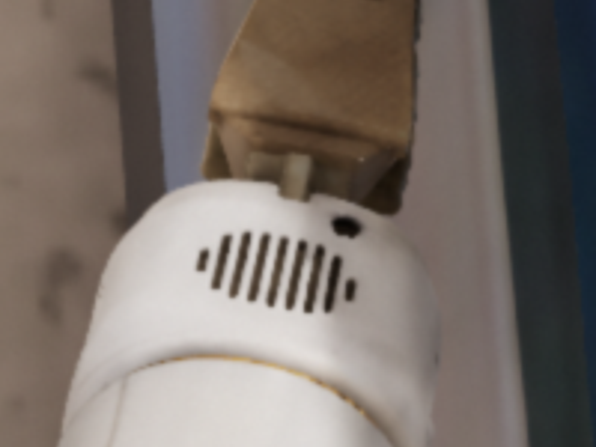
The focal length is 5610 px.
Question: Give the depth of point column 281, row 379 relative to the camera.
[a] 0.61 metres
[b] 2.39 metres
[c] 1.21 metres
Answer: c

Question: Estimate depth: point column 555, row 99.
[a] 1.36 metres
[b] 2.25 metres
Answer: a

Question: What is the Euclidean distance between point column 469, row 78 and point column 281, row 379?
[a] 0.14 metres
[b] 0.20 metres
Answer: b

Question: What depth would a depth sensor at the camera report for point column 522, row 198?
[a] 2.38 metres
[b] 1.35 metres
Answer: b

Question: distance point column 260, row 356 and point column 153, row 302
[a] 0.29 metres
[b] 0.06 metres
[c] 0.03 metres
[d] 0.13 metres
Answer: c

